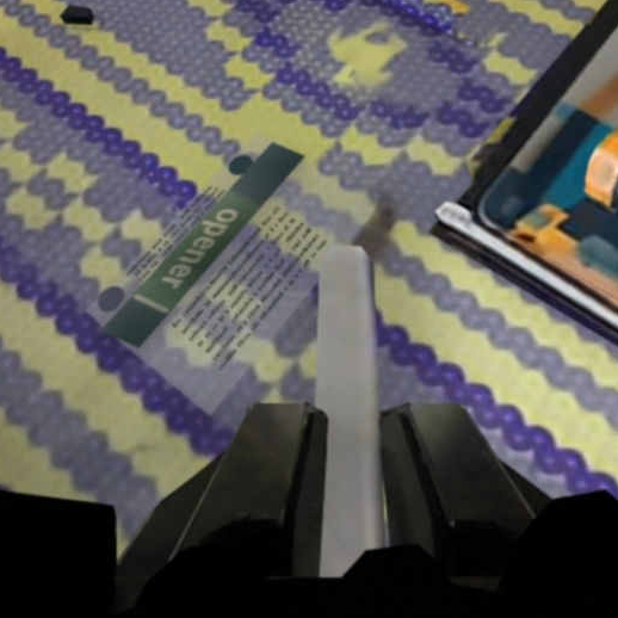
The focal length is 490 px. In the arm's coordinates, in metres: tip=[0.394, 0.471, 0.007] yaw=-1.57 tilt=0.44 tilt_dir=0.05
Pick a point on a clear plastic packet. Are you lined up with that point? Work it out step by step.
Clear plastic packet: at (222, 282)
Where the gripper would land: (355, 433)
Error right in the picture ≈ -0.043 m
Error up in the picture ≈ 0.048 m
Picture right, in the arm's axes = (cos(yaw), sin(yaw)) = (cos(-1.57), sin(-1.57)) = (0.001, -1.000)
Picture up, in the arm's axes = (-sin(yaw), cos(yaw)) = (1.000, 0.001)
Move = error right × picture right + error up × picture up = -0.043 × (0.001, -1.000) + 0.048 × (1.000, 0.001) = (0.048, 0.043) m
New position = tip + move = (0.394, 0.471) + (0.048, 0.043) = (0.442, 0.514) m
Length of the move = √(0.048² + 0.043²) = 0.064 m
Lined up (within 0.02 m)? 0.064 ≥ 0.02, so no
